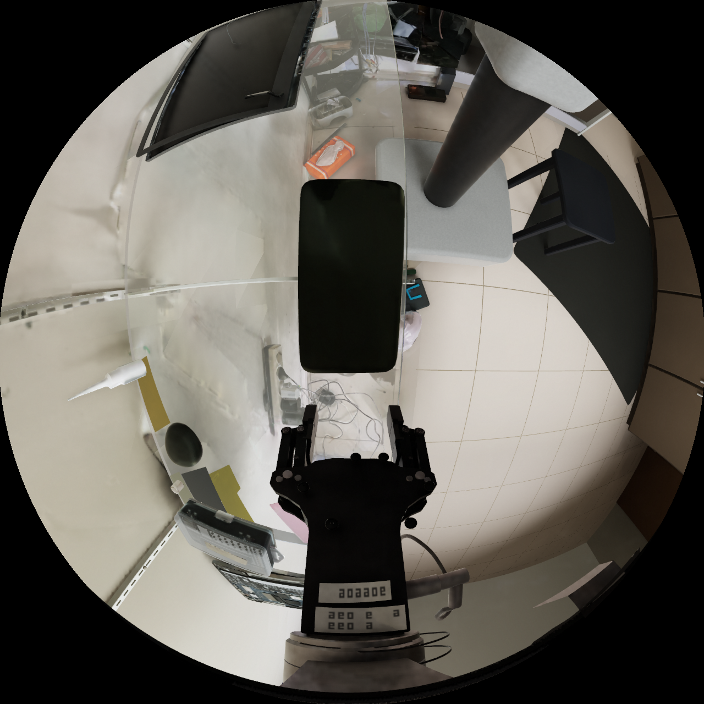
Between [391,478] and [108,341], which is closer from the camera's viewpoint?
[391,478]

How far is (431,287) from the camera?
1010 millimetres

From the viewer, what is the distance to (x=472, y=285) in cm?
98.7

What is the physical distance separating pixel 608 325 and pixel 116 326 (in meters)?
2.059

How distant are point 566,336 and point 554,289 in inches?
11.14

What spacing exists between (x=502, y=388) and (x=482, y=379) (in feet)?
0.464

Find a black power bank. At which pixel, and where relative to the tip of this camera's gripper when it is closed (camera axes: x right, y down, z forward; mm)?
[342, 279], offset (-7, -101, -5)

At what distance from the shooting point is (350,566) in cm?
7.5

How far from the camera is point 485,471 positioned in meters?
1.220

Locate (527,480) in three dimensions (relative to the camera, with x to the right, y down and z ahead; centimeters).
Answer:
(122.7, 89.7, 122.4)

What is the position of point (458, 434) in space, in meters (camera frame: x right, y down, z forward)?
(0.574, 0.444, 1.171)

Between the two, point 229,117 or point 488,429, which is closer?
point 229,117

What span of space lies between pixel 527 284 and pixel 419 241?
0.667 metres

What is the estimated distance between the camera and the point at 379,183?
156 millimetres

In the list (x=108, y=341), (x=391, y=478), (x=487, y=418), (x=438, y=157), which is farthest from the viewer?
(x=487, y=418)

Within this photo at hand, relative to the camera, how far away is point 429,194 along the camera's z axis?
25.76 inches

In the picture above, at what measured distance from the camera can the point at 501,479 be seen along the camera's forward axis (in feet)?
4.042

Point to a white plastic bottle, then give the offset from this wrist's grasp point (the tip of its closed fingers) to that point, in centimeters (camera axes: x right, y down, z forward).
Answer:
(131,369), offset (-27.2, -2.5, 2.9)

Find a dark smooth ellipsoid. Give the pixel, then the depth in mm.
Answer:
[178, 449], 229 mm

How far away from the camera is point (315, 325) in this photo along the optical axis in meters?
0.188

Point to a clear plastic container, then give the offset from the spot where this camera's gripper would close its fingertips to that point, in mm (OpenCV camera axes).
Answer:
(251, 547), offset (-139, 222, 56)
